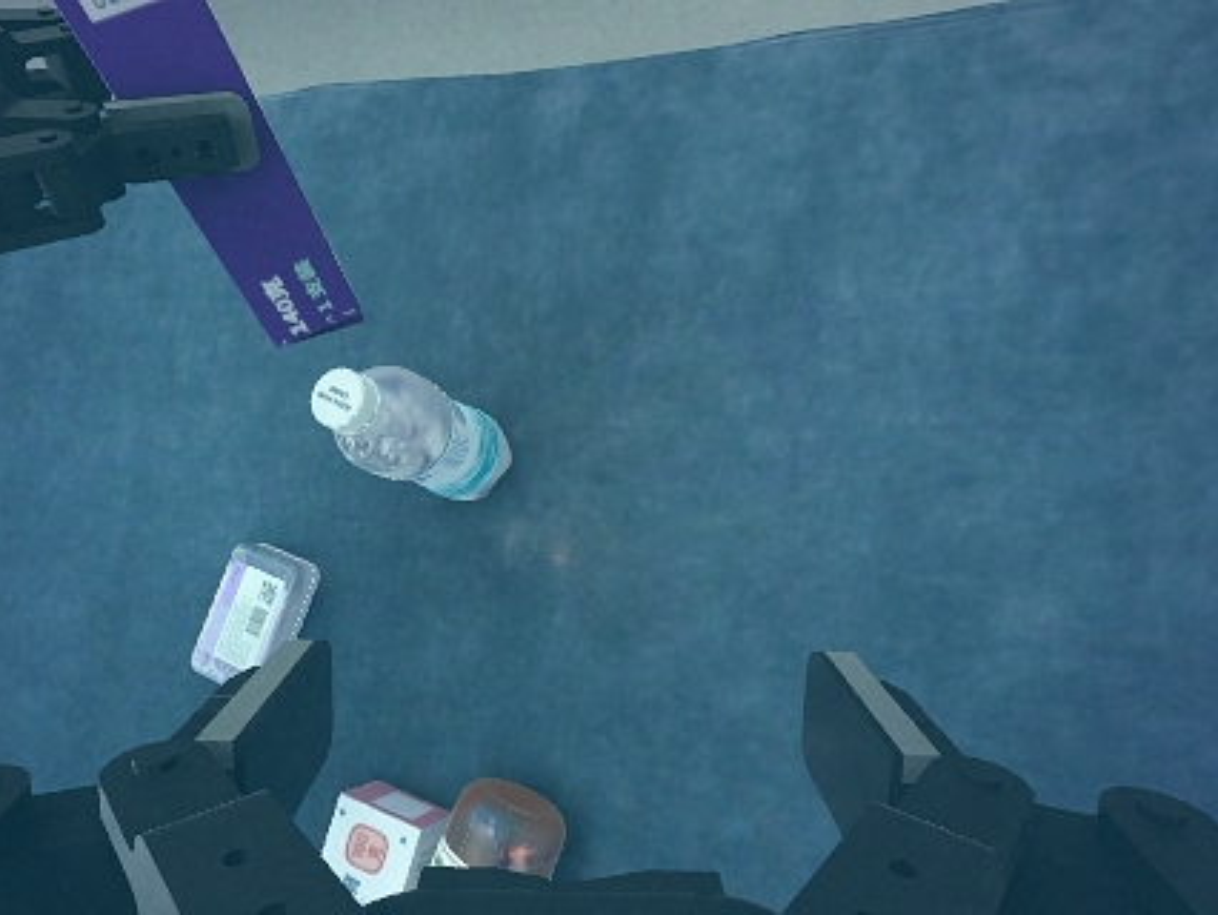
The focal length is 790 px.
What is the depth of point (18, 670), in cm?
62.3
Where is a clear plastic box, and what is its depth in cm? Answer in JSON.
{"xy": [235, 639], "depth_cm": 54.1}
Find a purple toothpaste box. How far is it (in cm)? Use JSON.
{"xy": [284, 247], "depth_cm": 27.4}
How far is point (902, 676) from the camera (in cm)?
44.0
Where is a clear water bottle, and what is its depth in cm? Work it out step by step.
Pixel: (418, 433)
Endpoints: (404, 480), (445, 397)
Size in the image = sqrt((445 - 404)^2 + (480 - 397)^2) = 93 px
Actual size: about 5.1 cm
Distance = focal length * actual size / size in the image = 790 * 5.1 / 93 = 43.3 cm
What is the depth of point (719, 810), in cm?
45.4
